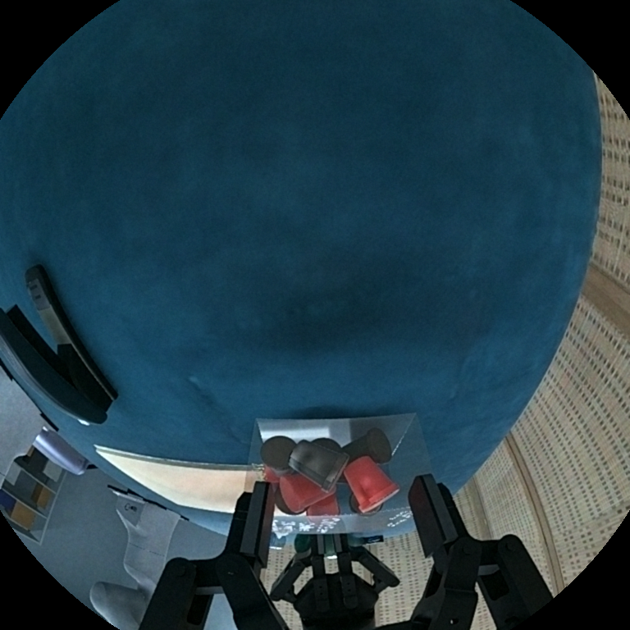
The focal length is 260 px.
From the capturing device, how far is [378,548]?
0.71 metres

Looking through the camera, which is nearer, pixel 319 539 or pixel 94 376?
pixel 94 376

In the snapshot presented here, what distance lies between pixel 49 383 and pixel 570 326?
2.207ft

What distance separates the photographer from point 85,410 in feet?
0.39

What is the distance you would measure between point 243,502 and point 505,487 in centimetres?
89.8

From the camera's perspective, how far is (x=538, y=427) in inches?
15.42

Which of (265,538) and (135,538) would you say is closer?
(265,538)

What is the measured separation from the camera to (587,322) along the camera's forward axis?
10.08 inches

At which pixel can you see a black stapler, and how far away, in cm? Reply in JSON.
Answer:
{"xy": [84, 389], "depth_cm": 12.3}

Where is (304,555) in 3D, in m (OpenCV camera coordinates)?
(-0.010, 0.225, 0.163)

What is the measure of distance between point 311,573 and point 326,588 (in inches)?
39.38

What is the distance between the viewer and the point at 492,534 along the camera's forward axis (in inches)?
21.95

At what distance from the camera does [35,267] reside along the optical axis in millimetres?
89

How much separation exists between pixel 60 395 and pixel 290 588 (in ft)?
0.84

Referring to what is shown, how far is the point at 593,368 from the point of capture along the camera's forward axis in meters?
0.24

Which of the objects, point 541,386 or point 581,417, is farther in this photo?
point 541,386

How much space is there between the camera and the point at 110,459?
25.5cm

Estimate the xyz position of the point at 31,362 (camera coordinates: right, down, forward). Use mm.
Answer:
(-167, 28, 81)
